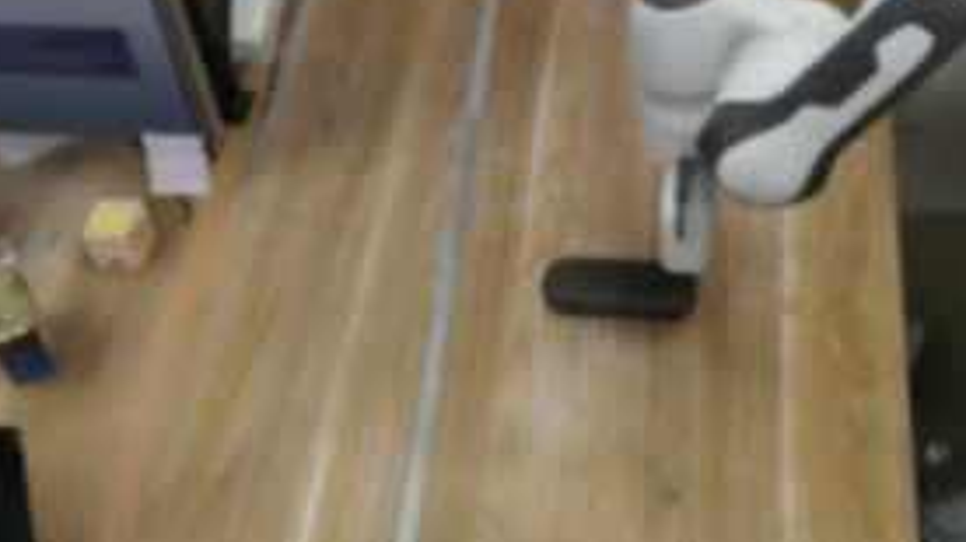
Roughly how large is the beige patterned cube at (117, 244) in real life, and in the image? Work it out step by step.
Real span ≈ 8.0 cm
Edges: (117, 200), (117, 269)
Span in pixels = 269 - 200 = 69 px
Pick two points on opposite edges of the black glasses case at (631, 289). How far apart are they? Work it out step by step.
Real span ≈ 15.9 cm
Edges: (542, 285), (699, 293)
Span in pixels = √((699 - 542)² + (293 - 285)²) = 157 px
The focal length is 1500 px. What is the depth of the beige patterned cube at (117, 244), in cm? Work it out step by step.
Depth = focal length · real span / span in pixels = 1500 · 8.0 / 69 = 173.9 cm
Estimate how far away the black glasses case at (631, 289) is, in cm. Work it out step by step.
Depth = focal length · real span / span in pixels = 1500 · 15.9 / 157 = 151.9 cm
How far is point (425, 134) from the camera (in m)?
1.76
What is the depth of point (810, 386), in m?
1.45
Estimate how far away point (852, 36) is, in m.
1.02
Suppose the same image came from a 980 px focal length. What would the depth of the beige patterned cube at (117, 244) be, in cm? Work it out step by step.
Depth = focal length · real span / span in pixels = 980 · 8.0 / 69 = 113.6 cm
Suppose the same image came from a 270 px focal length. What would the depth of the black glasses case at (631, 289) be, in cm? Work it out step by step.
Depth = focal length · real span / span in pixels = 270 · 15.9 / 157 = 27.3 cm
